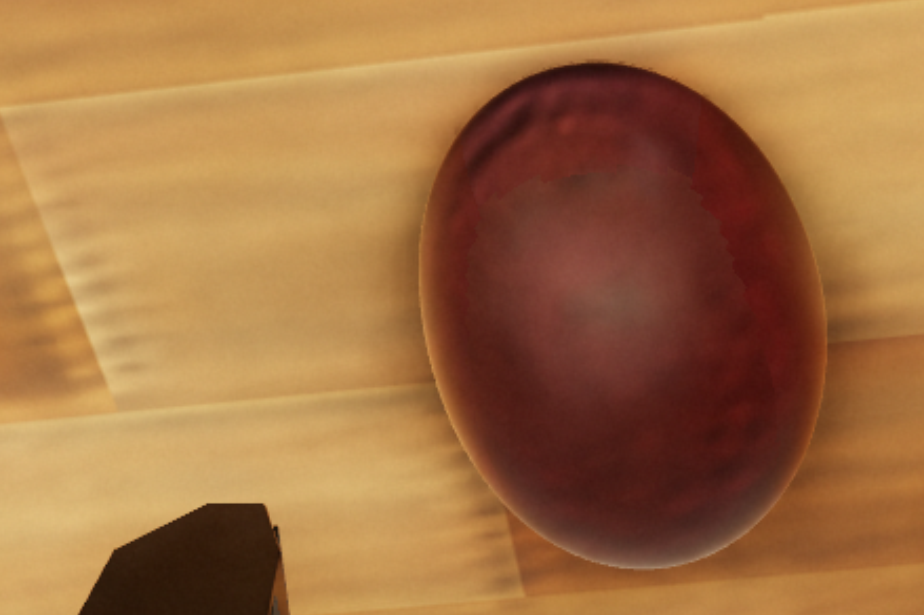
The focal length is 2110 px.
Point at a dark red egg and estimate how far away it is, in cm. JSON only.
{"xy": [624, 217], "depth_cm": 15.1}
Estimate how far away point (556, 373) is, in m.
0.157
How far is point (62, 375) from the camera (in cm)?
17.7
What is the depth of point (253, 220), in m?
0.165
